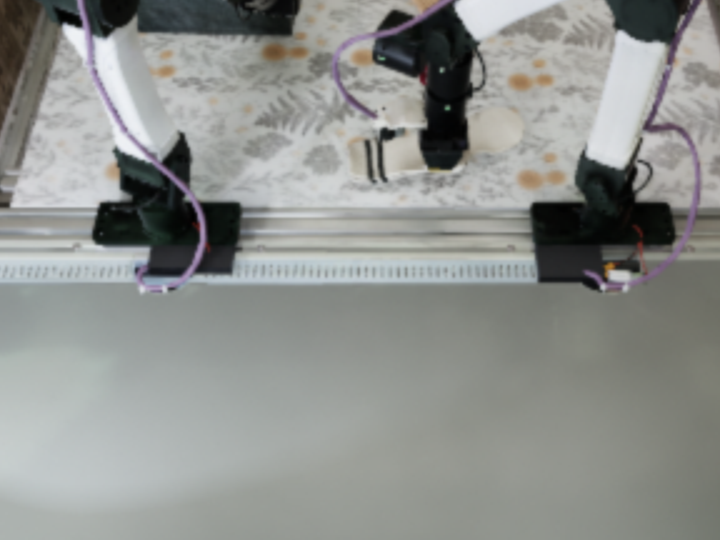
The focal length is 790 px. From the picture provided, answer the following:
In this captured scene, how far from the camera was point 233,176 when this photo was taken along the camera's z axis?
120.3cm

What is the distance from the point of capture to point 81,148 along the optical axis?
1.243 meters

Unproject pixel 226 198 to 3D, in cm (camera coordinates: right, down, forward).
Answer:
(-19.3, -10.1, 118.0)

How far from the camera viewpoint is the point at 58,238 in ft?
3.777

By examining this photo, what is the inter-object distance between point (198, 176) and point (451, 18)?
0.467 m

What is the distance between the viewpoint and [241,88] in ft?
4.275

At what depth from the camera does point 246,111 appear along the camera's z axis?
4.184 ft

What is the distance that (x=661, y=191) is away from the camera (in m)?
1.159

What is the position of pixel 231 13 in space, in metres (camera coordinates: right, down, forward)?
(-0.206, -0.414, 1.339)

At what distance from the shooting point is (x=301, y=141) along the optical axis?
1.237 meters

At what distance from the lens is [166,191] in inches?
41.80

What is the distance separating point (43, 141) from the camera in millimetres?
1254

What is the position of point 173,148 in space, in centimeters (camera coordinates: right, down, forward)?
(-23.0, -14.9, 101.8)
